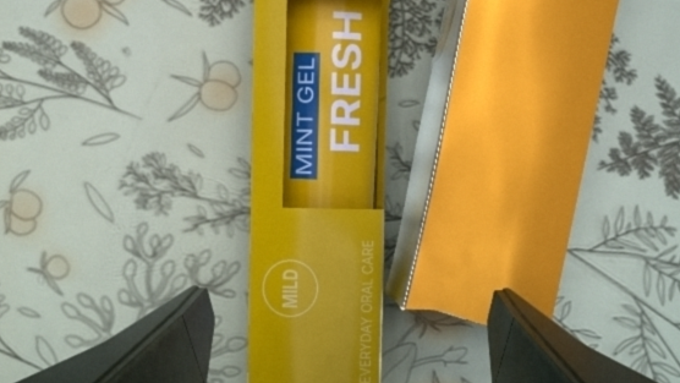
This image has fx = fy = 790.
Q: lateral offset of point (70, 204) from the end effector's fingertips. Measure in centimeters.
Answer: 8.5 centimeters to the left
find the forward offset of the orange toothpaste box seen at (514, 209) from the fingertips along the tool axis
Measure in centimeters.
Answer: 3.9 centimeters
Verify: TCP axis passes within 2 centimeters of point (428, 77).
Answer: no
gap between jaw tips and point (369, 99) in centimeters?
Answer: 8.2 centimeters
